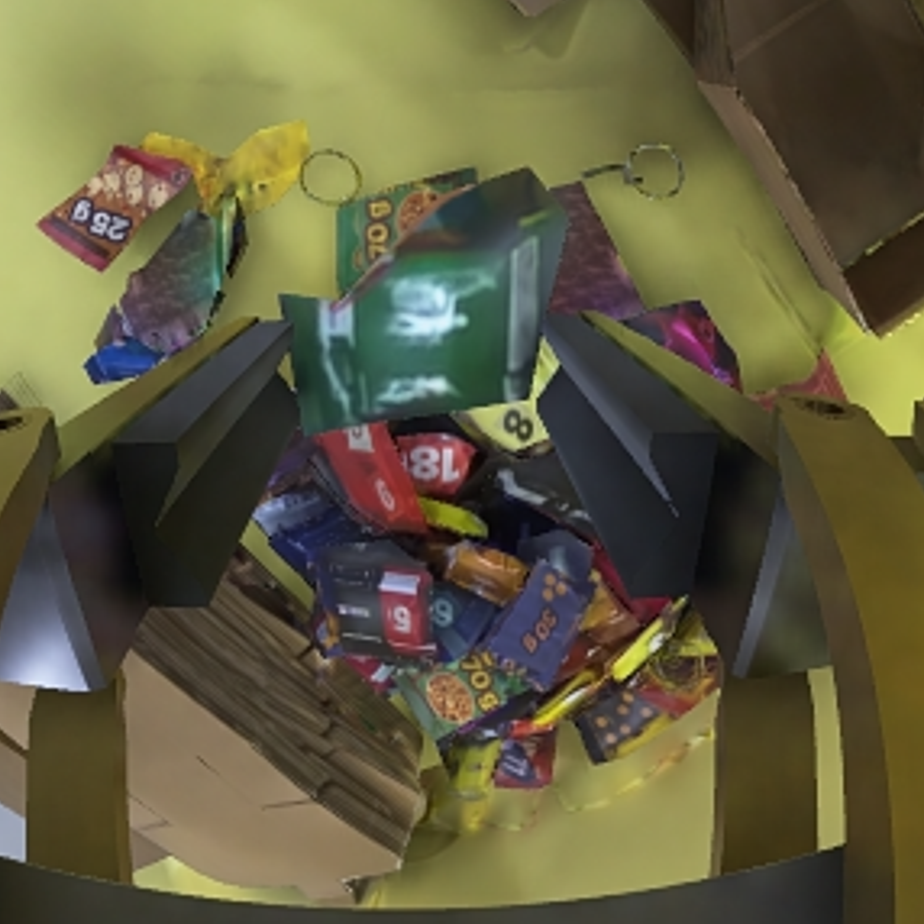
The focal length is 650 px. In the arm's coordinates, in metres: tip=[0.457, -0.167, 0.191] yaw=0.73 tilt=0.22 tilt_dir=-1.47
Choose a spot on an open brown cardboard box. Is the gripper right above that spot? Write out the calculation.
Open brown cardboard box: at (844, 88)
Where the gripper would land: (465, 223)
Gap right in the picture ≈ 0.156 m
Gap up in the picture ≈ 0.071 m
Picture right, in the arm's axes = (cos(yaw), sin(yaw)) = (cos(0.73), sin(0.73)) = (0.745, 0.667)
Picture up, in the arm's axes = (-sin(yaw), cos(yaw)) = (-0.667, 0.745)
Move = gap right * picture right + gap up * picture up = 0.156 * (0.745, 0.667) + 0.071 * (-0.667, 0.745) = (0.069, 0.157) m
Target = tip + move = (0.457, -0.167) + (0.069, 0.157) = (0.526, -0.010) m
Distance to move = sqrt(0.069^2 + 0.157^2) = 0.171 m
Lined up (within 0.02 m)? 0.171 >= 0.02, so no
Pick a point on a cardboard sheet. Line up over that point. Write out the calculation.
Cardboard sheet: at (231, 806)
Where the gripper would land: (465, 223)
Gap right in the picture ≈ -0.138 m
Gap up in the picture ≈ -0.328 m
Picture right, in the arm's axes = (cos(yaw), sin(yaw)) = (cos(0.73), sin(0.73)) = (0.745, 0.667)
Picture up, in the arm's axes = (-sin(yaw), cos(yaw)) = (-0.667, 0.745)
Move = gap right * picture right + gap up * picture up = -0.138 * (0.745, 0.667) + (-0.328) * (-0.667, 0.745) = (0.116, -0.336) m
Target = tip + move = (0.457, -0.167) + (0.116, -0.336) = (0.573, -0.503) m
Distance to move = sqrt(0.116^2 + (-0.336)^2) = 0.355 m
Lined up before the move (within 0.02 m)? 0.355 >= 0.02, so no
